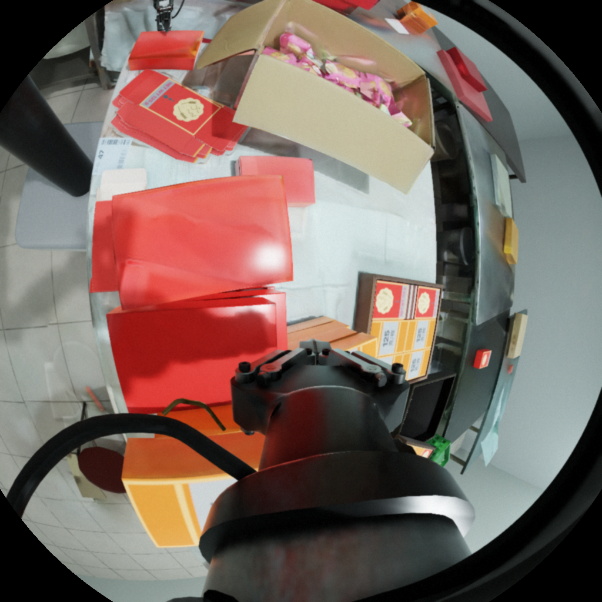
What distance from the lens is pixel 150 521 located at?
0.330 ft

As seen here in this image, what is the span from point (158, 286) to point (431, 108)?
2.197 feet

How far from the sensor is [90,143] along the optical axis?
19.31 inches

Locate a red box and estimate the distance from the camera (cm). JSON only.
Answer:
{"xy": [203, 221], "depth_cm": 18.0}

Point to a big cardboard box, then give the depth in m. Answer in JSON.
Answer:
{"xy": [330, 110], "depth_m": 0.328}

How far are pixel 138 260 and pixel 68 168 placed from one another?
1.964 feet

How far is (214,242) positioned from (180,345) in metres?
0.09

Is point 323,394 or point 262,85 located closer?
point 323,394

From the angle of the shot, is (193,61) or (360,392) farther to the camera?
(193,61)

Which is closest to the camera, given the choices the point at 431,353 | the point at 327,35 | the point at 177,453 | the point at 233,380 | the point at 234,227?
the point at 233,380

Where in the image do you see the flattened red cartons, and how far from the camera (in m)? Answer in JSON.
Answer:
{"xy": [164, 113], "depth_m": 0.332}

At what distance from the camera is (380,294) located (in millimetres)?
580

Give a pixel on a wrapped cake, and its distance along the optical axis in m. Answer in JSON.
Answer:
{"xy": [293, 44], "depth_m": 0.358}

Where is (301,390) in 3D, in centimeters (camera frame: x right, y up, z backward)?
(0.0, -3.4, -9.0)

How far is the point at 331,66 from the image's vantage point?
0.40 m

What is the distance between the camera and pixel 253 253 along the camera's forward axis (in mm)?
199

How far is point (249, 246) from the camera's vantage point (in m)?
0.20

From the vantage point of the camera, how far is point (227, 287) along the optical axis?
0.20 metres

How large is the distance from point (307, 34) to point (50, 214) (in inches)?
36.84

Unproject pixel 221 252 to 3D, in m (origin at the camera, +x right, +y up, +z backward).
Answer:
(-0.064, 0.039, -0.189)

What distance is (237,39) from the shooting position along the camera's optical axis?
0.24 metres
